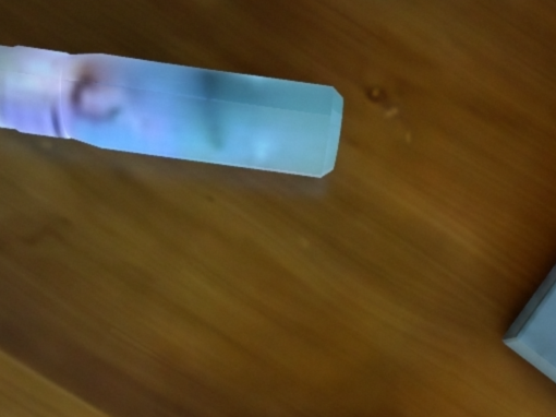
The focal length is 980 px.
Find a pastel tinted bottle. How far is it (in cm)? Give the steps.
Position in the image: (124, 102)
Opposite edges: (140, 152), (153, 62)
Size in the image = sqrt((153 - 140)^2 + (152 - 62)^2) = 91 px
Physical size: about 4.0 cm
Distance = focal length * physical size / size in the image = 980 * 4.0 / 91 = 43.1 cm
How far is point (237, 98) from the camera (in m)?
0.42
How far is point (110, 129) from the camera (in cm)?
42.0
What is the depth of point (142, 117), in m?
0.42
